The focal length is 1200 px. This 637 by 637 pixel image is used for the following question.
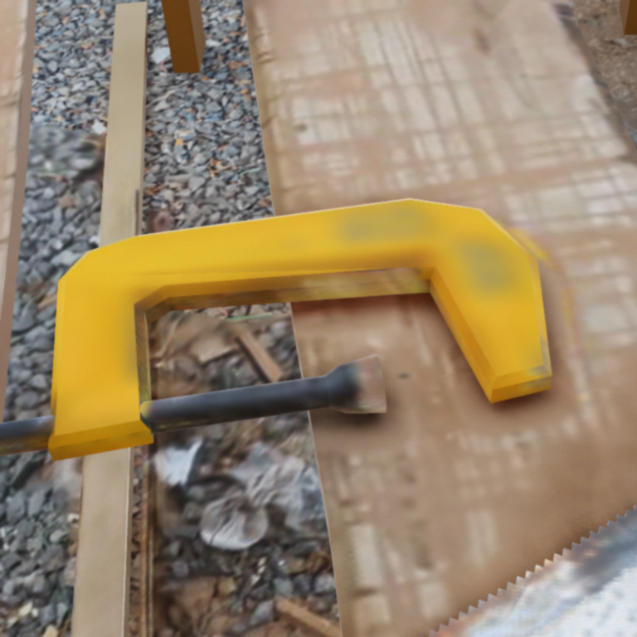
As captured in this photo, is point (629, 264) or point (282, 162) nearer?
point (629, 264)

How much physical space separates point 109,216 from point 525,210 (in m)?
1.303

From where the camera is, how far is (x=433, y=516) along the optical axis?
41.0 cm

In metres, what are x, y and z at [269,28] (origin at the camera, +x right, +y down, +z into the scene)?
(-0.025, -0.148, 0.614)

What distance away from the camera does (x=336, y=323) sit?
47.5 cm

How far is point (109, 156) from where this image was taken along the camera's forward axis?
185.4 cm

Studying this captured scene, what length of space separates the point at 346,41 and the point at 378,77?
0.034 metres

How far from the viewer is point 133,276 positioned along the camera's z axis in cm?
47.0

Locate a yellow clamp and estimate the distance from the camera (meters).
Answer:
(88, 408), 0.429 meters

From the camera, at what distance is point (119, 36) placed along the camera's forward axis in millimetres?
2102

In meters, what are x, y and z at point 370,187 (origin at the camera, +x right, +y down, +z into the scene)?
(0.023, -0.058, 0.529)

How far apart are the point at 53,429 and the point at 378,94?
24.1 cm

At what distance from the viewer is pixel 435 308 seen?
0.476m

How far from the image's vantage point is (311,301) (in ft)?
1.590

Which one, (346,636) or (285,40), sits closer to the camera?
(346,636)

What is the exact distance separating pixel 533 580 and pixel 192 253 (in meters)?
0.186

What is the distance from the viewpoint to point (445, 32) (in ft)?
1.967

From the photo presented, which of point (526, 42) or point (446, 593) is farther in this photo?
point (526, 42)
